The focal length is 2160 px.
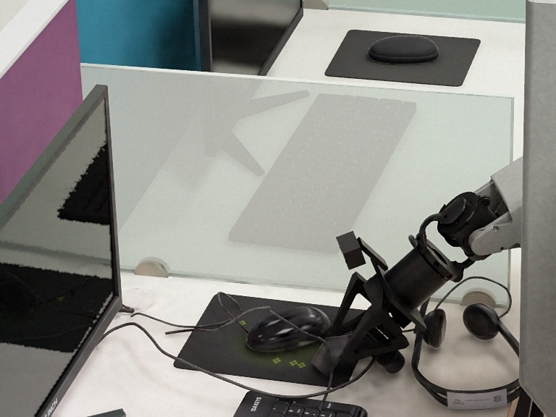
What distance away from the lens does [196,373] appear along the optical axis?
8.686ft

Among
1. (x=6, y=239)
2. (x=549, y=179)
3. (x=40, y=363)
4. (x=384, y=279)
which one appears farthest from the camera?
(x=384, y=279)

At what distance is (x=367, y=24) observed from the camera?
355.7 centimetres

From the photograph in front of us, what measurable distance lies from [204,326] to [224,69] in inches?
16.78

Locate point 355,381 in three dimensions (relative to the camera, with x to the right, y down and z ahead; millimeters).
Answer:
(95, 211, 2620)

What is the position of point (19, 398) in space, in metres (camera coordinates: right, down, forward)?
(-0.280, 0.206, 2.332)

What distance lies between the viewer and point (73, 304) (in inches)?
97.29

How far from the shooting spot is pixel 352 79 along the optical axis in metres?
3.373

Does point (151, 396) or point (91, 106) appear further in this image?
point (151, 396)

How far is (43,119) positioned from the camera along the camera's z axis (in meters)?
2.628

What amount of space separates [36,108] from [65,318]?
0.292 metres

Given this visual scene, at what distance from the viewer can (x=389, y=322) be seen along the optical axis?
8.406 feet

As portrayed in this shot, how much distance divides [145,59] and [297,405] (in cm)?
67.4

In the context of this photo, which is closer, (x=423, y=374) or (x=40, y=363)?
(x=40, y=363)

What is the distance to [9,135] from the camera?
252.1 centimetres

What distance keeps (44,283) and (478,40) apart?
1.306m

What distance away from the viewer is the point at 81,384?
2.635m
